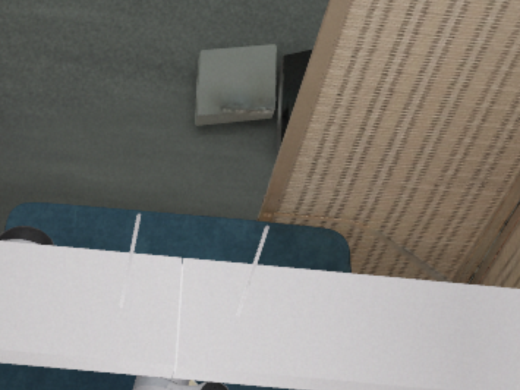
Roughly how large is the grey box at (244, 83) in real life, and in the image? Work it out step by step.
Physical span: about 19.2 cm
Endpoints: (196, 88), (275, 81)
Apparent span = sqrt((275 - 196)^2 + (88 - 81)^2) = 79 px
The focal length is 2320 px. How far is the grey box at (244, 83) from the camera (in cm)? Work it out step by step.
Depth = focal length * physical span / apparent span = 2320 * 19.2 / 79 = 563.8 cm
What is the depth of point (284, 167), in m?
4.549
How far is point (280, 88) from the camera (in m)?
5.604
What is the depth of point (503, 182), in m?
4.560
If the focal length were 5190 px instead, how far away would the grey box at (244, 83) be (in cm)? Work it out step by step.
Depth = focal length * physical span / apparent span = 5190 * 19.2 / 79 = 1261.4 cm
